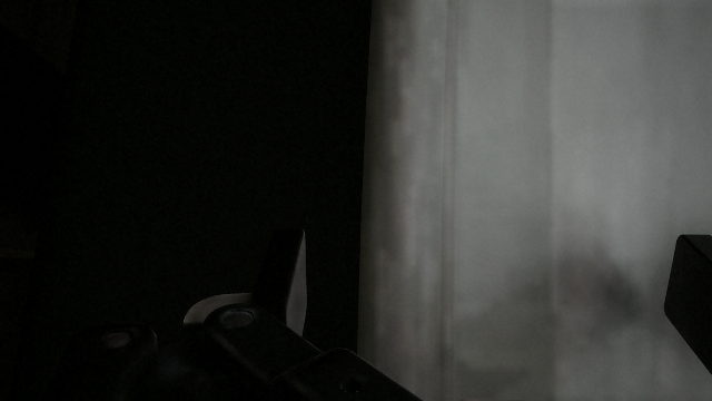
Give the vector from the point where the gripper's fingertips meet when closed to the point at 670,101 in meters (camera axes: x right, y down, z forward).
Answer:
(0.053, -0.037, 0.007)

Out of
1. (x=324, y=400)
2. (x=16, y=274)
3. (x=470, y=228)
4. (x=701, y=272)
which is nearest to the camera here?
(x=324, y=400)

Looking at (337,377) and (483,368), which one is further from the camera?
(483,368)

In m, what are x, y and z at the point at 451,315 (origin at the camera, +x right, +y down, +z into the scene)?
(0.022, 0.027, 0.160)

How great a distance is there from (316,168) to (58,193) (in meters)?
0.13

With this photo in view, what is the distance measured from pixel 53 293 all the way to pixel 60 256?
1.8 cm

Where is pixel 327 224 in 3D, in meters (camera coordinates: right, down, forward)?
(-0.014, 0.012, 0.327)

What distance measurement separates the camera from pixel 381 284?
167mm

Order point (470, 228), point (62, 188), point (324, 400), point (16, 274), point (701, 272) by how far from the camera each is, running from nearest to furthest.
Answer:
point (324, 400) < point (701, 272) < point (470, 228) < point (62, 188) < point (16, 274)

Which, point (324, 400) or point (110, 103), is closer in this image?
point (324, 400)

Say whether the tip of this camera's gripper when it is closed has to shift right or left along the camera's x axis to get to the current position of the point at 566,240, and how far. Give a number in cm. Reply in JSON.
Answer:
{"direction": "right", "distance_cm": 2.1}

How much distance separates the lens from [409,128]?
0.558ft

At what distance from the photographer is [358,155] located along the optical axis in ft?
1.09

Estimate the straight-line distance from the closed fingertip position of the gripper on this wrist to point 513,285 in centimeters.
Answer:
1.5

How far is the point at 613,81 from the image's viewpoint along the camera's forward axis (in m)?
0.18

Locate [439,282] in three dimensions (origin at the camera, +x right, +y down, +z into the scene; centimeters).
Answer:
(2.0, 2.0, 16.2)

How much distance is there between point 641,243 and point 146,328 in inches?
4.79

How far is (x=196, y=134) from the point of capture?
0.34 meters

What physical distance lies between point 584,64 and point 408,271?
7.0 cm

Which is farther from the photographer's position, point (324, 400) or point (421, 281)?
point (421, 281)

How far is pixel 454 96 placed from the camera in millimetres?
170

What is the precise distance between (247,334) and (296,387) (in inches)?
0.79

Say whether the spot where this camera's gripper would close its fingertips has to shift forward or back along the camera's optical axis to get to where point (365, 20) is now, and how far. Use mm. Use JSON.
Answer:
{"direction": "forward", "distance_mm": 173}

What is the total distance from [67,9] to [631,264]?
82.4 cm

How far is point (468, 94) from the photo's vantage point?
0.17m

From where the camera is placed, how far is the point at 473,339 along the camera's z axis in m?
0.16

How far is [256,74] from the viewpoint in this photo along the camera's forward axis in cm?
34.1
